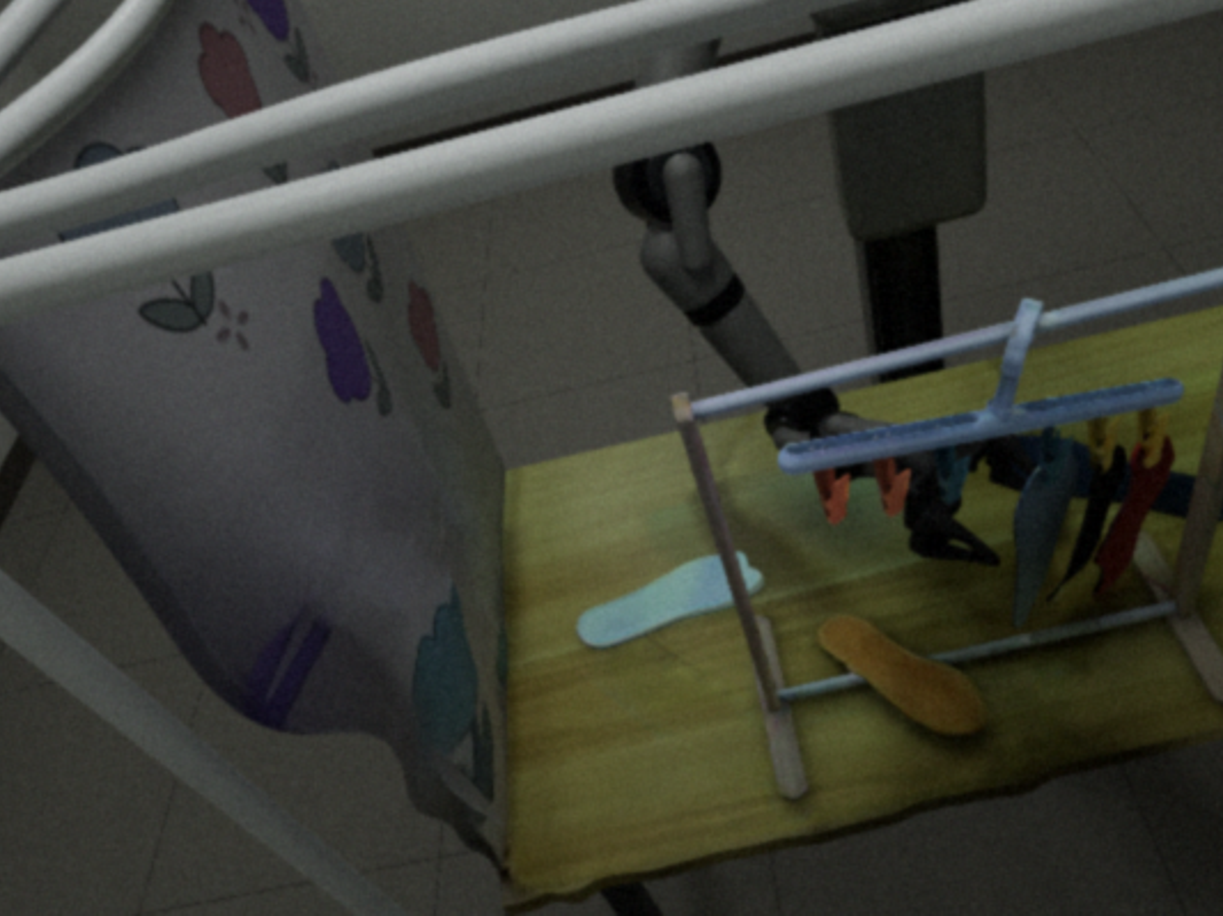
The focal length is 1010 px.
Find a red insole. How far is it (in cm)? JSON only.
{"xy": [1155, 476], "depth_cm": 90.2}
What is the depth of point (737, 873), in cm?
169.4
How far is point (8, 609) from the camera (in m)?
0.53
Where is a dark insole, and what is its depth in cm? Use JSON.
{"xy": [1097, 499], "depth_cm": 90.5}
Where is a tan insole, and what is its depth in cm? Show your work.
Location: (907, 676)
Edge pixels: (817, 631), (986, 722)
Apparent span = √((986 - 817)² + (722 - 631)²) = 192 px
Real span ≈ 20.6 cm
Distance = focal length × real span / apparent span = 1010 × 20.6 / 192 = 108.4 cm
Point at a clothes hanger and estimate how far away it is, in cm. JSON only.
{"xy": [843, 451], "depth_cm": 72.0}
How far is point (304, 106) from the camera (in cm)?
41.0
